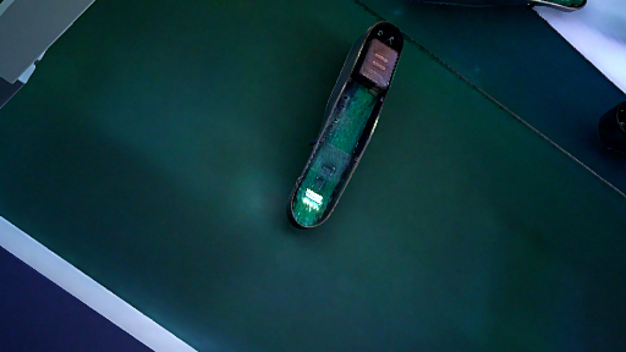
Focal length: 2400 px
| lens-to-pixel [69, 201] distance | 7 ft. |
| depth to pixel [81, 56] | 7 ft. |
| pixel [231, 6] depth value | 7 ft. |
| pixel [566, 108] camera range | 7 ft. |
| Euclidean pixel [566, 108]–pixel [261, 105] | 1 ft. |
